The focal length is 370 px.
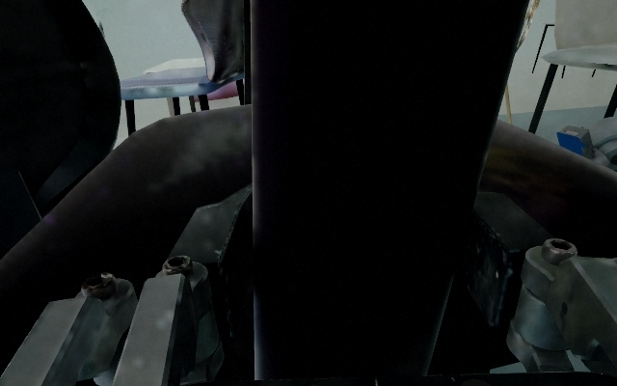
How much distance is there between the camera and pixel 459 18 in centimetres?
6.8

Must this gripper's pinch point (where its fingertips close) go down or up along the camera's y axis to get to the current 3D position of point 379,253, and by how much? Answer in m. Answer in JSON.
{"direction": "down", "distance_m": 0.018}

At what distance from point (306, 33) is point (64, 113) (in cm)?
50.5

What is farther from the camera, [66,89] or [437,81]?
[66,89]

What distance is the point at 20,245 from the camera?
10.05 inches

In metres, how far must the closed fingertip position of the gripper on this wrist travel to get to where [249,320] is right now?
0.087

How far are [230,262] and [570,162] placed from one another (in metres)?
0.281

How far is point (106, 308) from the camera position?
0.206 ft

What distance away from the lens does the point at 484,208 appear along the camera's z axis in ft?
0.298

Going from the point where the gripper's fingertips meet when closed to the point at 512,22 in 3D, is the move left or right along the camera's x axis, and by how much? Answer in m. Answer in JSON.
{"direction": "right", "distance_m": 0.027}

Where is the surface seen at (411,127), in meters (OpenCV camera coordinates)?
(0.021, -0.013, 0.076)

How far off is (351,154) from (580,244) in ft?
0.640

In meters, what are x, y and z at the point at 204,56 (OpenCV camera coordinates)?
(-0.315, -0.414, 1.137)

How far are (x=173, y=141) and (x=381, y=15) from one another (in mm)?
351

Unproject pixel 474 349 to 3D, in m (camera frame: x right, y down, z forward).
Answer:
(0.081, 0.077, 0.183)

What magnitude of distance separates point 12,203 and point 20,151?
5.6cm

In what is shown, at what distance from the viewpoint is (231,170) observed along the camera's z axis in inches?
11.40

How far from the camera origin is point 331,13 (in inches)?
2.55

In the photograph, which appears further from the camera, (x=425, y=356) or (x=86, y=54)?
(x=86, y=54)

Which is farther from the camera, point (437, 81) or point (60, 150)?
point (60, 150)

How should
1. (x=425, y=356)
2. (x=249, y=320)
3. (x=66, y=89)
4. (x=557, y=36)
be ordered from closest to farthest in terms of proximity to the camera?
(x=425, y=356) → (x=249, y=320) → (x=66, y=89) → (x=557, y=36)

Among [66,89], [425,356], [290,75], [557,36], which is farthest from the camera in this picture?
[557,36]

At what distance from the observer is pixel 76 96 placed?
483mm

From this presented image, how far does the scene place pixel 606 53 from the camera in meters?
1.035

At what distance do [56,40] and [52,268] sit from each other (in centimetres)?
35.8

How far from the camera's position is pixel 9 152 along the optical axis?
1.249 feet

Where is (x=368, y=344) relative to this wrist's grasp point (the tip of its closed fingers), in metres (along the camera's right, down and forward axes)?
(0.005, 0.045, -0.033)
